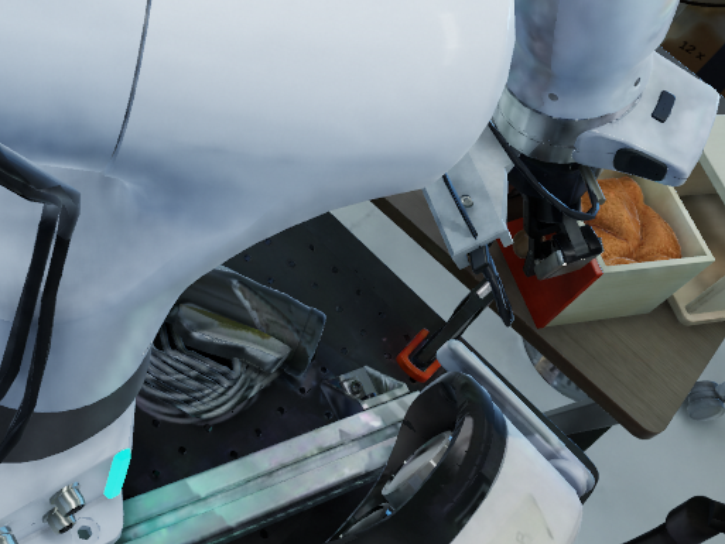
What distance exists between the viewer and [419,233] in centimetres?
85.1

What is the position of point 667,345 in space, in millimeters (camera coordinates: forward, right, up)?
(885, 261, -64)

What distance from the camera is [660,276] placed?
82.1cm

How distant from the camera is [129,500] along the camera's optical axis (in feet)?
1.840

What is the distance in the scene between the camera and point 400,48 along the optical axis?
0.280 m

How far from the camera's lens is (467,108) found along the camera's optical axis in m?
0.301

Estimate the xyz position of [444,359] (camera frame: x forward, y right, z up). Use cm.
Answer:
(59.8, 4.8, -5.3)

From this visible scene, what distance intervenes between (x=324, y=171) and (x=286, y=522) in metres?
0.393

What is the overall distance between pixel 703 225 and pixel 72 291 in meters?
0.759

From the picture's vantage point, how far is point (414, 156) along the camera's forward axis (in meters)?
0.307

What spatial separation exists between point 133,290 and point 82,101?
100mm

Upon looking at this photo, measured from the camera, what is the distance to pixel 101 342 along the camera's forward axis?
0.376 meters

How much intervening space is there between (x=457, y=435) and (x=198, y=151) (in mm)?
303

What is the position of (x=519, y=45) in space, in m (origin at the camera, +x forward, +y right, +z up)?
(0.564, 0.086, 0.126)

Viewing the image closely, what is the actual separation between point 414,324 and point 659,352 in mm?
233

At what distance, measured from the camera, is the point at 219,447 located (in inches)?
25.48

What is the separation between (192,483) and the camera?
0.583m
